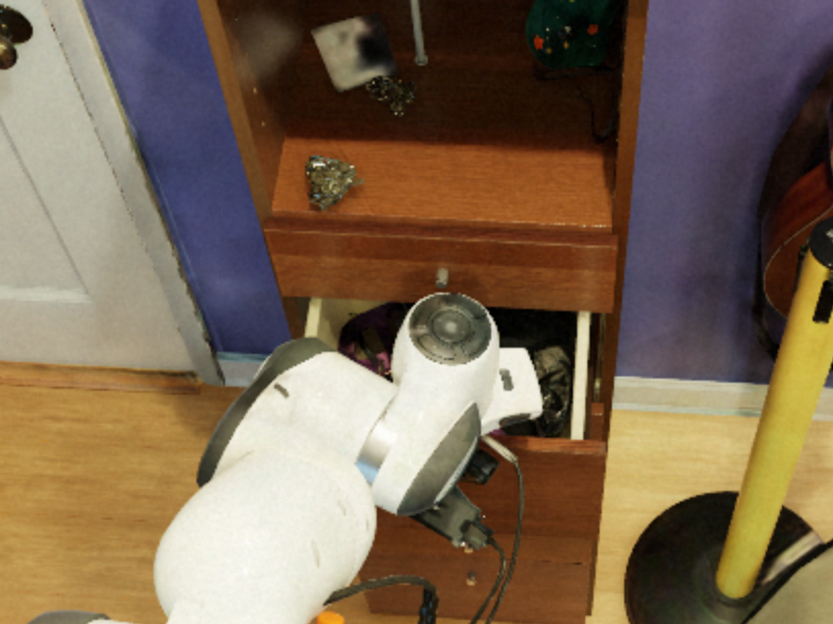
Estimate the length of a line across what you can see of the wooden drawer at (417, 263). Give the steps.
Physical span: about 34.9 cm
Edges: (270, 256), (615, 274)
Apparent span = sqrt((615 - 270)^2 + (274 - 256)^2) = 345 px
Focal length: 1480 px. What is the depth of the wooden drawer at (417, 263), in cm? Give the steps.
Depth = focal length * physical span / apparent span = 1480 * 34.9 / 345 = 149.7 cm
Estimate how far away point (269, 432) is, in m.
1.011
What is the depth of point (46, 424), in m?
2.579
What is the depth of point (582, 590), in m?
2.255
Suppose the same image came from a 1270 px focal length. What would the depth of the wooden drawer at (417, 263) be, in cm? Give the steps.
Depth = focal length * physical span / apparent span = 1270 * 34.9 / 345 = 128.5 cm
